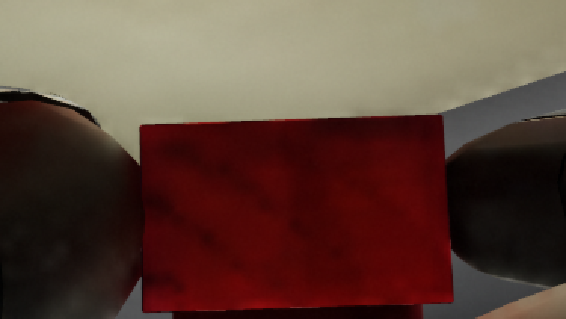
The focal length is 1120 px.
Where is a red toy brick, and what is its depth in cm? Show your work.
Pixel: (234, 250)
Opposite edges: (142, 241), (449, 230)
Size in the image = √((449 - 142)² + (241 - 230)²) = 307 px
Real size ≈ 3.2 cm
Depth = focal length · real size / size in the image = 1120 · 3.2 / 307 = 11.7 cm
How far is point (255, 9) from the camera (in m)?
0.169
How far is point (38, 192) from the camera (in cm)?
9.8
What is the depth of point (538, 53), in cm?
18.1
